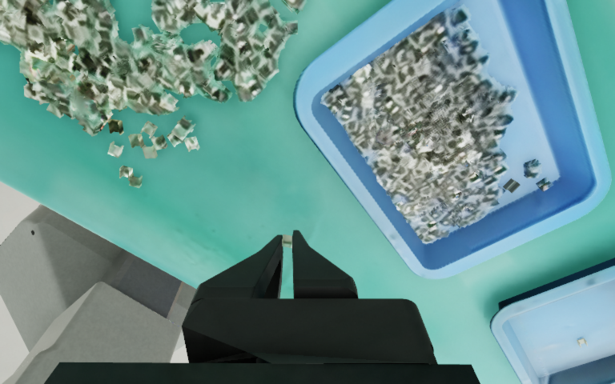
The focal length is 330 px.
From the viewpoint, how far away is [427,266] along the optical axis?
8.25 inches

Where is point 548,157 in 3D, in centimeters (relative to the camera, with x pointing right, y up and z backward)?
(13.8, 2.0, -18.7)

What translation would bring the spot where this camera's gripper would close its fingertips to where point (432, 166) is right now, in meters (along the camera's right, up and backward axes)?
(0.080, 0.042, 0.000)

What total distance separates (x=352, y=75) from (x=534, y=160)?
117 millimetres

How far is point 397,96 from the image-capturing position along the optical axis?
163 millimetres

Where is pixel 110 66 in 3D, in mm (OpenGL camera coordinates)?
(-93, 59, -154)

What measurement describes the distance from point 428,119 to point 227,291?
0.428 feet

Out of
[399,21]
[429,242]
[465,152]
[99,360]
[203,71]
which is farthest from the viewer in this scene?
[99,360]

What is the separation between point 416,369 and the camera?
0.262 ft

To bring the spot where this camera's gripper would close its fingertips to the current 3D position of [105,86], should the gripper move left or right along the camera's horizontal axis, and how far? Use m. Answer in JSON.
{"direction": "left", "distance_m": 0.088}

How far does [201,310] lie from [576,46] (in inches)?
7.17

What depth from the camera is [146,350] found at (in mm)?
513

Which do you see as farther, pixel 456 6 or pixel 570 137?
pixel 570 137

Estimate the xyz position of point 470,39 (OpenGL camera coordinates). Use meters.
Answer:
(0.075, 0.070, -0.151)

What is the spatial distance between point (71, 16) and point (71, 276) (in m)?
0.702

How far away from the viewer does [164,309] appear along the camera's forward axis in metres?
0.600

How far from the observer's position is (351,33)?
0.138 meters

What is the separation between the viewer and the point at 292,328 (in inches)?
3.71

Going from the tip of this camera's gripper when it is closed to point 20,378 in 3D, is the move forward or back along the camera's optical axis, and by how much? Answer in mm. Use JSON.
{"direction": "forward", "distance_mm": 204}

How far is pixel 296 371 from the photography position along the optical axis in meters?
0.079

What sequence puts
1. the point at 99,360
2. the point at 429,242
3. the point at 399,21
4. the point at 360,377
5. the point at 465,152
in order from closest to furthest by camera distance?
the point at 360,377, the point at 399,21, the point at 465,152, the point at 429,242, the point at 99,360

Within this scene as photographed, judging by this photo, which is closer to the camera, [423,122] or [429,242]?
[423,122]

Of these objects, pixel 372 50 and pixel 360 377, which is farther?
pixel 372 50

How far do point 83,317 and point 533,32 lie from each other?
589 millimetres

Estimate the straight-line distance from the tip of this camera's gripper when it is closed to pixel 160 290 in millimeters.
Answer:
533

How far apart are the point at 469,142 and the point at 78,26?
197 mm

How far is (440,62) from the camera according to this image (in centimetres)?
15.5
